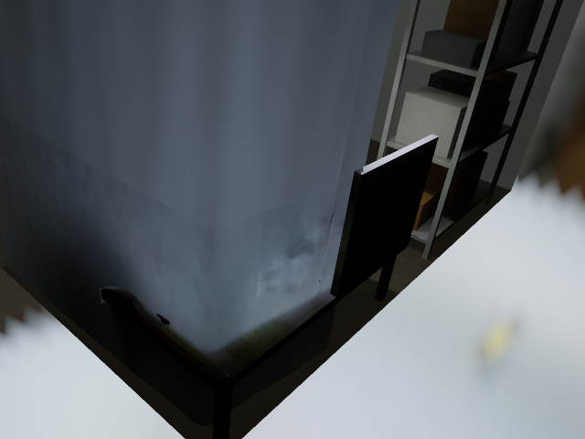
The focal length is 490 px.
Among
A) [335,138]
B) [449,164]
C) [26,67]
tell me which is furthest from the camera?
[449,164]

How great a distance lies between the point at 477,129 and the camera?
2.657 m

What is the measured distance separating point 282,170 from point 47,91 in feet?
2.579

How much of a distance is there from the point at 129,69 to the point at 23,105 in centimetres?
63.3

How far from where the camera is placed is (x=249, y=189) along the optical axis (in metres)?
1.293

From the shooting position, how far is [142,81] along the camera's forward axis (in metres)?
1.218

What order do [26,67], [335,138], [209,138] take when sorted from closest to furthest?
[209,138] < [335,138] < [26,67]

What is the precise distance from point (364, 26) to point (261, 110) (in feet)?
1.280

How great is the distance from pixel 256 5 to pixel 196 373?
3.366ft

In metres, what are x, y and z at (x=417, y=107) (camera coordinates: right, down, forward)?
(0.641, -0.575, 2.519)

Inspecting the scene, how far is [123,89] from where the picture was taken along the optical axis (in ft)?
4.176

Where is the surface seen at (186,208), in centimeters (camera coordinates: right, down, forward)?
(-27.9, -3.0, 128.7)

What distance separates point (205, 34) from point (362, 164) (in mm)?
742

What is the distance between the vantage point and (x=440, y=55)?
2.359m

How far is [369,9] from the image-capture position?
1.314 metres

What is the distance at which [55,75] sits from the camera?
1.448 m

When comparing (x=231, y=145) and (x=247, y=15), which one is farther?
(x=231, y=145)

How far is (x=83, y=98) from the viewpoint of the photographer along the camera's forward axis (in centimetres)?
139.6

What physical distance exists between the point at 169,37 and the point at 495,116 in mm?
2244

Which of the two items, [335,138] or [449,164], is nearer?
[335,138]

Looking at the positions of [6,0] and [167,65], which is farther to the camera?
[6,0]

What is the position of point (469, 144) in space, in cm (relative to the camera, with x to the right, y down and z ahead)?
(97.8, -41.7, 271.0)

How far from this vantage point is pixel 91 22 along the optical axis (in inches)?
49.35
